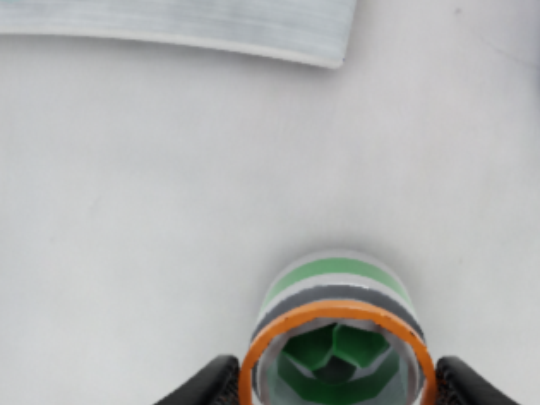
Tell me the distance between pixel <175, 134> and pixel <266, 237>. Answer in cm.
roughly 4.6 centimetres
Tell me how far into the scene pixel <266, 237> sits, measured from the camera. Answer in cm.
Depth: 15.8 centimetres.
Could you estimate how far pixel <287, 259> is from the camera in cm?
Its depth is about 15.8 centimetres.
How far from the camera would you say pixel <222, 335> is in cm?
It's 16.7 centimetres away.
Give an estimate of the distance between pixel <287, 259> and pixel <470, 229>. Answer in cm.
My estimate is 6.2 centimetres.
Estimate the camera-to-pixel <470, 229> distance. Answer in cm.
It's about 14.8 centimetres away.
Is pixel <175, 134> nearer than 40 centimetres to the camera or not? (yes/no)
Yes.
